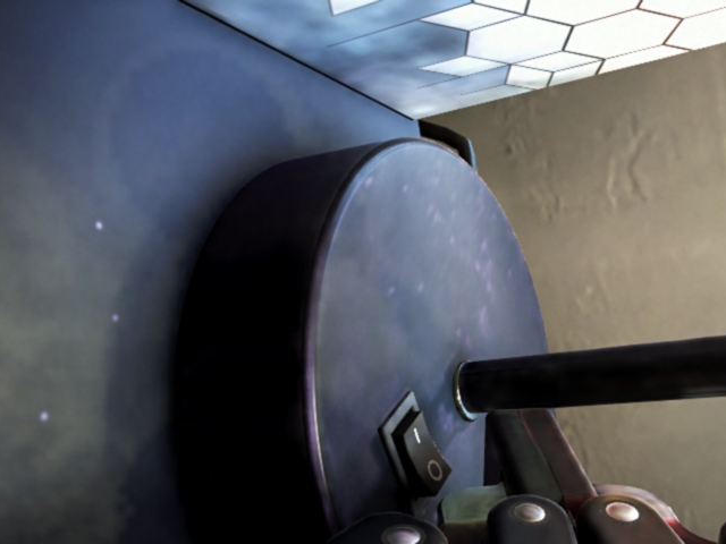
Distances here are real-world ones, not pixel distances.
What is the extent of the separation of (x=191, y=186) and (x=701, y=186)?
8.67 inches

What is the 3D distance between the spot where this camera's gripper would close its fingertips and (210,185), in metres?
0.083

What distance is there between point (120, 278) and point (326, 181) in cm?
4.4

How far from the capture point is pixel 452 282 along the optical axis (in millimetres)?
193

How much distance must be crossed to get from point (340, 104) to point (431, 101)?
0.031m

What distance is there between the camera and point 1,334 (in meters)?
0.131

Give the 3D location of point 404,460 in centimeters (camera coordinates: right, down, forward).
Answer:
(0.8, 3.6, 16.1)

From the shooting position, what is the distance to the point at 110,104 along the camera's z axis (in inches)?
6.14

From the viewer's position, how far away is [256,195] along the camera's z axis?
6.89 inches

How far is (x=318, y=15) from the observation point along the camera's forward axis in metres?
0.184

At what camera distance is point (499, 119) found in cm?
35.6

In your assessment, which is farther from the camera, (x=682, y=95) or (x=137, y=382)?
(x=682, y=95)

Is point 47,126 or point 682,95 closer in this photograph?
point 47,126

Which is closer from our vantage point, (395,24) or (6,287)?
(6,287)

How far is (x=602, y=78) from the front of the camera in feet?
1.090

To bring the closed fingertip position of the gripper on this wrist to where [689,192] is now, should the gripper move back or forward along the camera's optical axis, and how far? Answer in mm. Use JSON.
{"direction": "forward", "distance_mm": 155}

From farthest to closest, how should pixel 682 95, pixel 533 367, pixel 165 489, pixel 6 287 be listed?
1. pixel 682 95
2. pixel 533 367
3. pixel 165 489
4. pixel 6 287

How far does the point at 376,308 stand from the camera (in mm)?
163

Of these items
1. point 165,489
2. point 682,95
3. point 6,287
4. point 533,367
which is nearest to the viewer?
point 6,287

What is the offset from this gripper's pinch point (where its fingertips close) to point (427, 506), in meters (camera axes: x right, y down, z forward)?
(-0.016, 0.011, 0.005)

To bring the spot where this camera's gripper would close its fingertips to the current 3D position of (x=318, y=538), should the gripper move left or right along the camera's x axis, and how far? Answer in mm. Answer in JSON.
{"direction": "left", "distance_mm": 37}

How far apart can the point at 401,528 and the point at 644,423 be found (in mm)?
249

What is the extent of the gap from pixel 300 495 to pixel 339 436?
12 mm

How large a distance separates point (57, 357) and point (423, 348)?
2.92 inches

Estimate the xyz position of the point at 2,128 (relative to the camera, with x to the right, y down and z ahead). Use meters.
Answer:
(-0.058, -0.023, 0.136)

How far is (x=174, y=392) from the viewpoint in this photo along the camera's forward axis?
0.157 m

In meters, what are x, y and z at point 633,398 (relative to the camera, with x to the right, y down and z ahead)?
(0.054, 0.025, 0.165)
